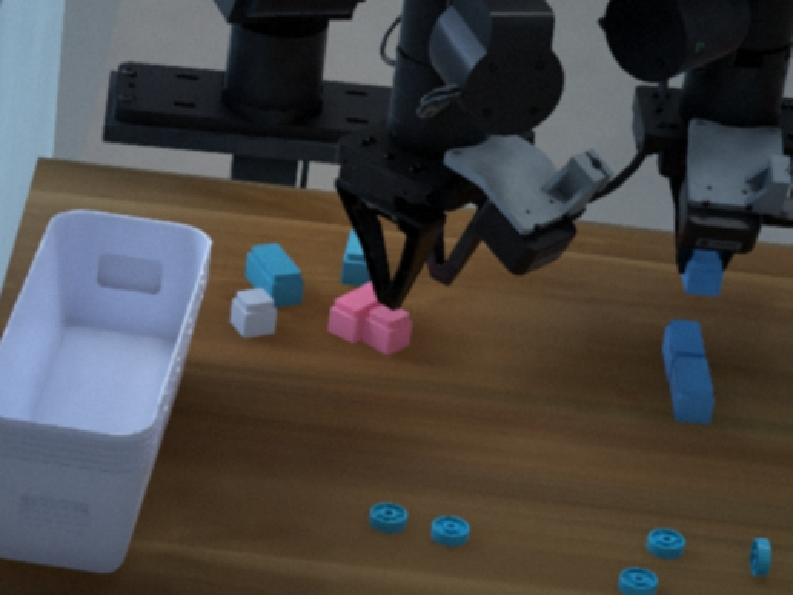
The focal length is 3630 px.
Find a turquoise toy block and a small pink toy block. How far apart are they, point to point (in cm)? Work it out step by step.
Turquoise toy block: at (282, 275), depth ≈ 211.2 cm
Small pink toy block: at (386, 326), depth ≈ 207.8 cm
Offset across the image ≈ 6.6 cm
Depth offset = 211.2 − 207.8 = 3.4 cm
Total distance = √(offset across the image² + depth offset²) = √(6.6² + 3.4²) = 7.4 cm
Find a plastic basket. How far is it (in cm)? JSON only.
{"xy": [120, 342], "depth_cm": 201.9}
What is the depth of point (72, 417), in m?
1.943
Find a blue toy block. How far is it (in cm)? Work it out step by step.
Pixel: (706, 269)
Edges: (685, 270), (723, 274)
Size in pixels = √((723 − 685)² + (274 − 270)²) = 38 px
True size ≈ 2.2 cm
Depth = focal length × true size / size in pixels = 3630 × 2.2 / 38 = 210.2 cm
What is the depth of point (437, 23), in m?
1.944
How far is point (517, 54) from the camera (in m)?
1.901
